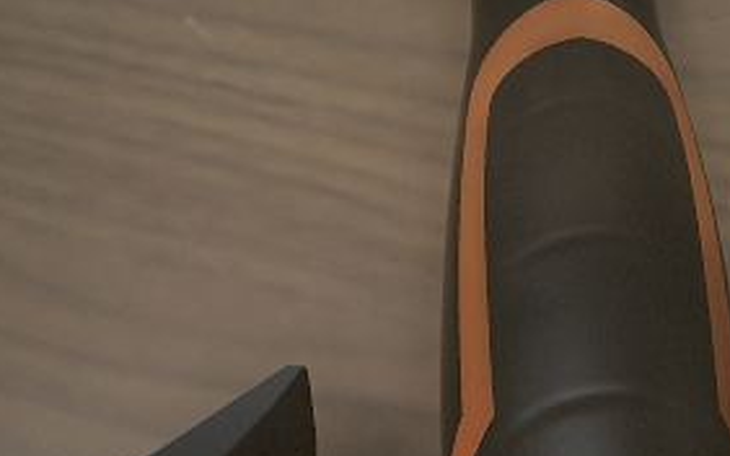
The depth of point [707, 260] is 99 mm.
The depth of point [363, 332] is 134 mm.
The depth of point [192, 413] is 132 mm.
The depth of point [441, 66] is 154 mm.
